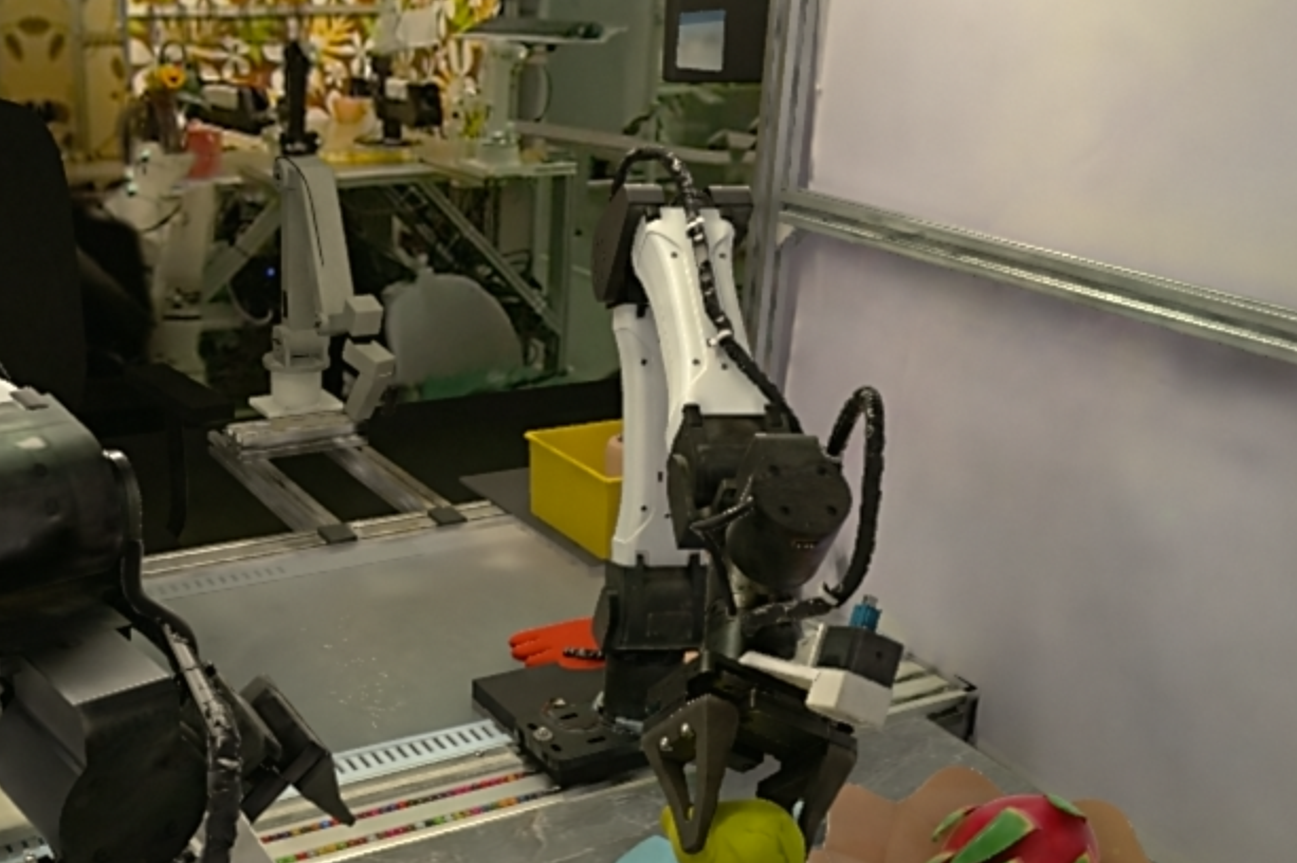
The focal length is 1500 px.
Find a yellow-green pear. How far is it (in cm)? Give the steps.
Location: (747, 836)
Opposite edges: (674, 857), (804, 857)
Apparent span = 804 - 674 = 130 px
Physical span ≈ 6.7 cm
Distance from the camera = focal length * physical span / apparent span = 1500 * 6.7 / 130 = 77.3 cm
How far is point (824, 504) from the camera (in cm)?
82.2
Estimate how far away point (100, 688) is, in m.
0.50
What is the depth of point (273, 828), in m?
1.08
